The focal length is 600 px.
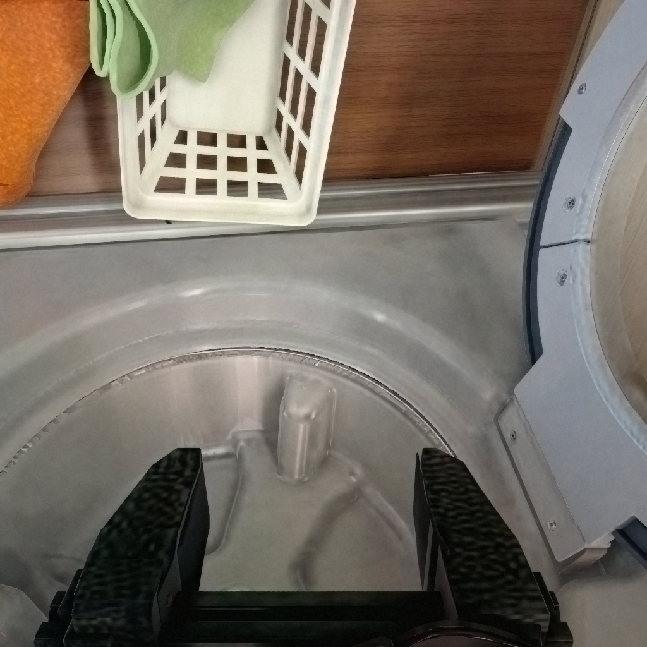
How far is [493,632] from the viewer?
0.102m

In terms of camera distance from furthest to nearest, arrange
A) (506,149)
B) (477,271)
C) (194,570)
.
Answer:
(506,149)
(477,271)
(194,570)

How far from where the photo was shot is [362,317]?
1.058ft

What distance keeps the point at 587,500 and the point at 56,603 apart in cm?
18.1

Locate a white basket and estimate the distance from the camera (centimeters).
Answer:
(239, 95), 33.6 centimeters

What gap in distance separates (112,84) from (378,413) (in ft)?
0.670

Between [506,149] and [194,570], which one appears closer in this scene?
[194,570]

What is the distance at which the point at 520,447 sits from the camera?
0.261 meters

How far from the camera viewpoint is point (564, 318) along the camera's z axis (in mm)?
246

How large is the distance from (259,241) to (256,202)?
0.034 metres

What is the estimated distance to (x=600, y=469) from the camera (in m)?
0.217

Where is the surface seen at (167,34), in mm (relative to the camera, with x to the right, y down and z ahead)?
(-70, -131, 272)

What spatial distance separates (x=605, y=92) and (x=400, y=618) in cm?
22.1

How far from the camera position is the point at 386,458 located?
0.342 m

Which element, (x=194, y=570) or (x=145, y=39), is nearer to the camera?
(x=194, y=570)

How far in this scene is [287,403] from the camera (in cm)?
33.6

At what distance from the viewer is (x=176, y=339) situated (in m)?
0.334

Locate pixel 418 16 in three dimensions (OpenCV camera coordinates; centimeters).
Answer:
(5.1, -16.4, 32.2)
